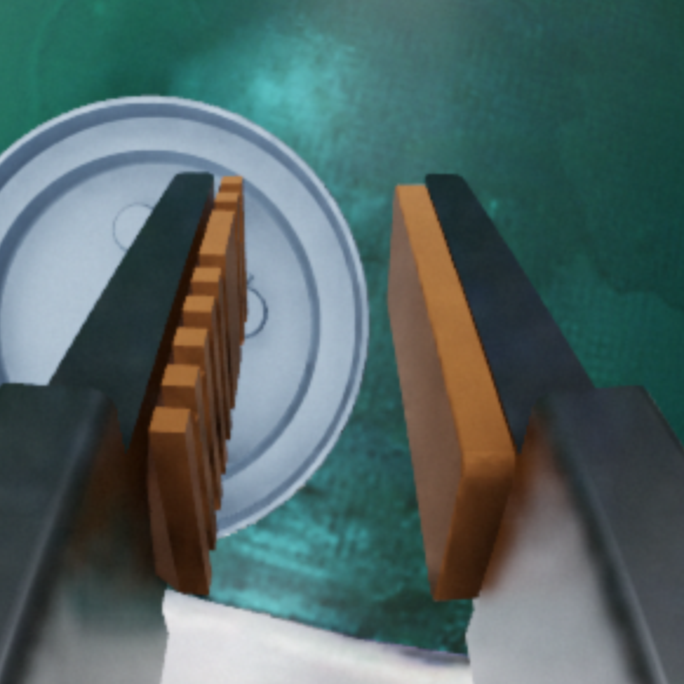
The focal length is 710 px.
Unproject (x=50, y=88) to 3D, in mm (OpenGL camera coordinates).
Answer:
(-62, 52, -133)

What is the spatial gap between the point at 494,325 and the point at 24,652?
36 mm

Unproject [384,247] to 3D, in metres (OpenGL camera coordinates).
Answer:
(0.008, 0.018, -0.135)

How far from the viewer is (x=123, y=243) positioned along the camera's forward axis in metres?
0.100

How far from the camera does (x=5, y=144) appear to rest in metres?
0.132

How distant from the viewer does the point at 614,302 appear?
0.449 ft

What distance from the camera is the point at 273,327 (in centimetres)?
10.3

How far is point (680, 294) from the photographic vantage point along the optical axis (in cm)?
13.8

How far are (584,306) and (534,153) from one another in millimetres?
33

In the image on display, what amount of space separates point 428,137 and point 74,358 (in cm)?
10.8

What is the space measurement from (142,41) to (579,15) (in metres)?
0.097

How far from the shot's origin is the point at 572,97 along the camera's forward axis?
0.138 m

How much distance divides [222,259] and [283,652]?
0.335 ft

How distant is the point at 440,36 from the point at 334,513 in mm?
99

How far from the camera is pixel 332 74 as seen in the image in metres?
0.136

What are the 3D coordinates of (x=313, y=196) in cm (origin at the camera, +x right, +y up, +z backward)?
(-0.4, 2.1, -9.9)

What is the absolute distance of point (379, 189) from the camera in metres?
0.135

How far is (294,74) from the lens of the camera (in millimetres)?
135
